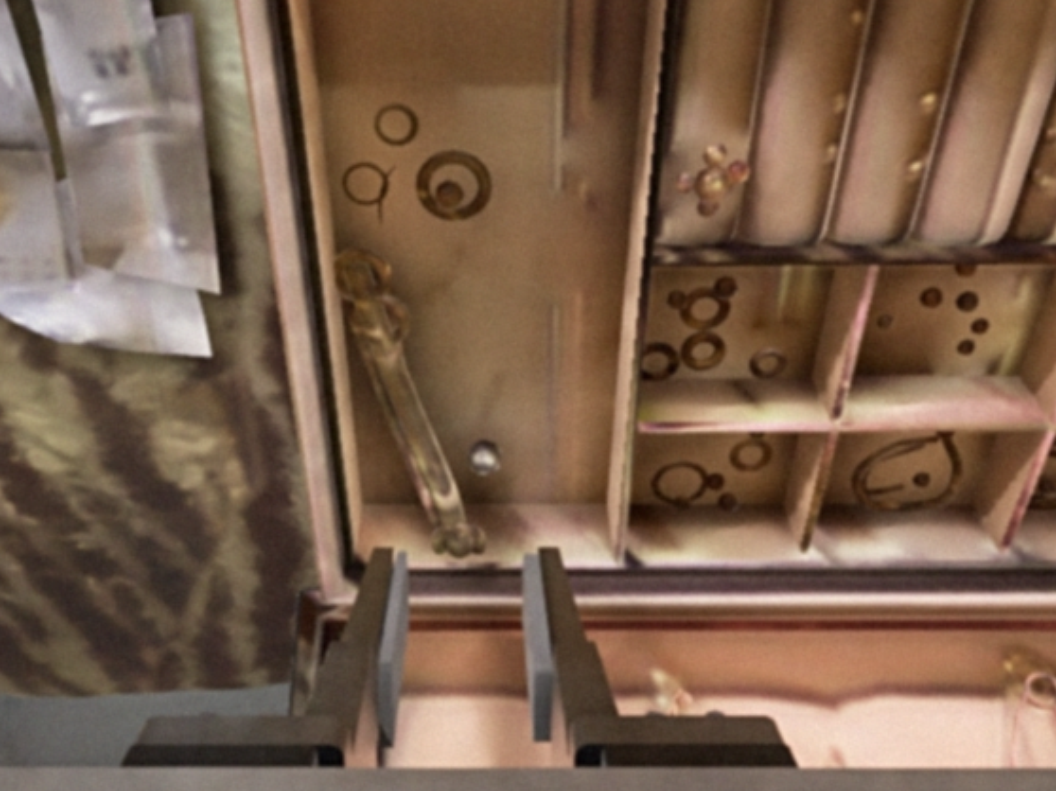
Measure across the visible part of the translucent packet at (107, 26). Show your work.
True size: about 2.2 cm
Opposite edges: (43, 39), (153, 17)
Apparent size = sqrt((153 - 43)^2 + (39 - 17)^2) = 112 px
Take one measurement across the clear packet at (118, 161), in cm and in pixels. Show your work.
True size: about 3.1 cm
Opposite edges: (64, 167), (206, 152)
Apparent size = sqrt((206 - 64)^2 + (167 - 152)^2) = 143 px
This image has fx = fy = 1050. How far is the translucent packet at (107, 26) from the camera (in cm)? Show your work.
Distance = focal length * true size / apparent size = 1050 * 2.2 / 112 = 20.6 cm
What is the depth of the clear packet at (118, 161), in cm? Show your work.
Distance = focal length * true size / apparent size = 1050 * 3.1 / 143 = 22.8 cm
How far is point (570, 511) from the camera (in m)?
0.246
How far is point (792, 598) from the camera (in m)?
0.230
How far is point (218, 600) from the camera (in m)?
0.313
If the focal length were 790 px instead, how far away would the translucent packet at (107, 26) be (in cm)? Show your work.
Distance = focal length * true size / apparent size = 790 * 2.2 / 112 = 15.5 cm
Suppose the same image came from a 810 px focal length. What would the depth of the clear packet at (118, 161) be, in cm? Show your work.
Distance = focal length * true size / apparent size = 810 * 3.1 / 143 = 17.6 cm
